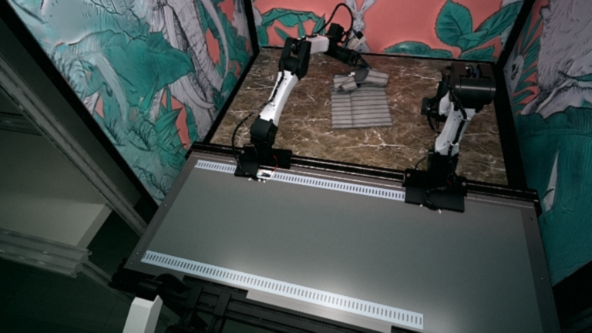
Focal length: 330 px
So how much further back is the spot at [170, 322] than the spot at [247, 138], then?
About 0.30 metres

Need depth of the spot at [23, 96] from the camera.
About 0.83 metres

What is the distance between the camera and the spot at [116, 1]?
About 0.87 metres

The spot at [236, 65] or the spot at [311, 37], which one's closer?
The spot at [311, 37]

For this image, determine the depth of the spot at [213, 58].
About 1.41 metres

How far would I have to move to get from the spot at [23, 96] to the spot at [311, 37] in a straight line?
About 0.89 metres

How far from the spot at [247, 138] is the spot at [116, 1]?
About 0.64 metres

